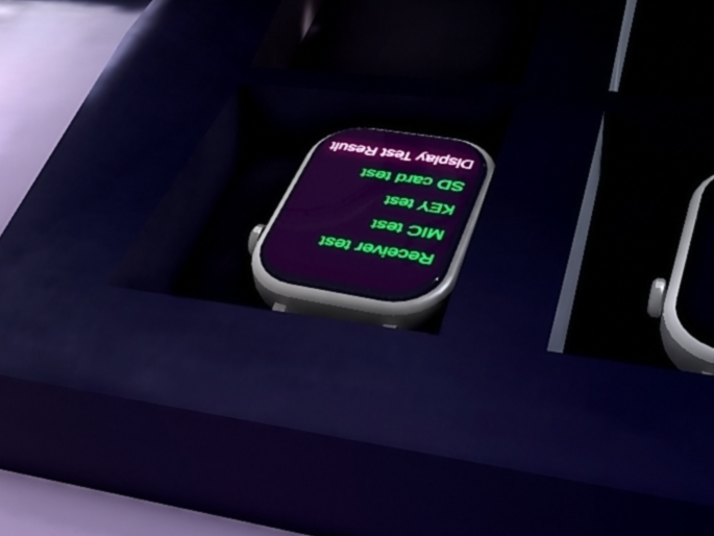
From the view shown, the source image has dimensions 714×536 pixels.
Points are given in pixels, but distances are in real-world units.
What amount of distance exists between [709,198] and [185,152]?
93mm

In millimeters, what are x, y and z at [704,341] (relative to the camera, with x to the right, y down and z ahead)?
(52, 11, 168)

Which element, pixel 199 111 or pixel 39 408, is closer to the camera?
pixel 39 408

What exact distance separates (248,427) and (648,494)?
0.06m

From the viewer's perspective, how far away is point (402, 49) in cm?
24.9

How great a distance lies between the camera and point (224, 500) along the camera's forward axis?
172mm

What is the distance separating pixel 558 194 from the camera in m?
0.19

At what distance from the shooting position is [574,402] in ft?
0.50

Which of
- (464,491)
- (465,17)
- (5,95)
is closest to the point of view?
(464,491)

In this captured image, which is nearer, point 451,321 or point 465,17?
point 451,321

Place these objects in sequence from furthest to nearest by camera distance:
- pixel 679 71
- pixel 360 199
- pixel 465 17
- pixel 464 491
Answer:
pixel 465 17 > pixel 679 71 > pixel 360 199 > pixel 464 491

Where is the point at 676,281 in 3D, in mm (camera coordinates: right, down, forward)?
(50, 2, 177)

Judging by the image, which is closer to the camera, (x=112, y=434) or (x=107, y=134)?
(x=112, y=434)

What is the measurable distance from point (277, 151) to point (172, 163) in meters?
0.03

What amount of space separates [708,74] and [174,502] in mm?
137

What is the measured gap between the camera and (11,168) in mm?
262

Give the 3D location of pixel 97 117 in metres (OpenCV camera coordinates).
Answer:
(-0.049, -0.029, 0.210)

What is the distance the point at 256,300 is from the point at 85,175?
3.9 centimetres

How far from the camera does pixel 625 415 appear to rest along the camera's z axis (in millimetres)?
151

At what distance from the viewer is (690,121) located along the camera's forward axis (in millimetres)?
200

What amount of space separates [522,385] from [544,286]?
0.78 inches

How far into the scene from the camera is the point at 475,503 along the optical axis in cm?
15.4

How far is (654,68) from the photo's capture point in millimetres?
233
